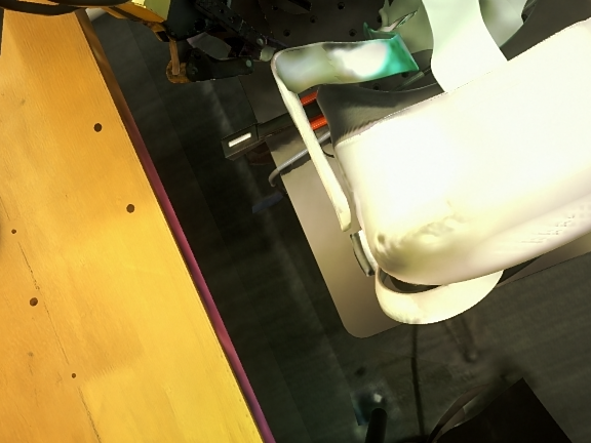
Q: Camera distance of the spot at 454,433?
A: 124.2 cm
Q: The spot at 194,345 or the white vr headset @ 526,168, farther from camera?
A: The spot at 194,345
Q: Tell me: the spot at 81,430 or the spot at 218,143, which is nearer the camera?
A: The spot at 81,430
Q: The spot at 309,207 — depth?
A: 49.7 cm
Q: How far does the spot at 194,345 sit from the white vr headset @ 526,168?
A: 34.7 cm
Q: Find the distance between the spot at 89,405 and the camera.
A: 52.4 cm
